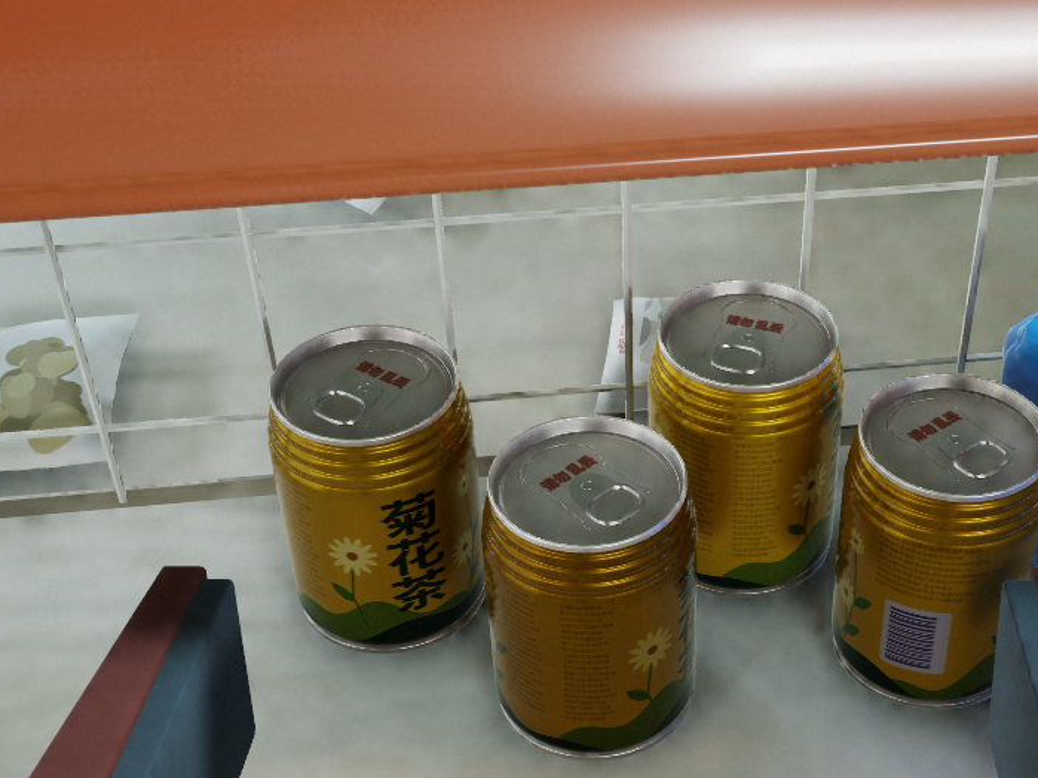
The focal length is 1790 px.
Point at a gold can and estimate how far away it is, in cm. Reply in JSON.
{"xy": [743, 429], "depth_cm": 55.8}
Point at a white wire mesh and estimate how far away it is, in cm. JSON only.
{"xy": [204, 238], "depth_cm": 57.3}
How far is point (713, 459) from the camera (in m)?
0.57
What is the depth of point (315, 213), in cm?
75.8
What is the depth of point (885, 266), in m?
0.74
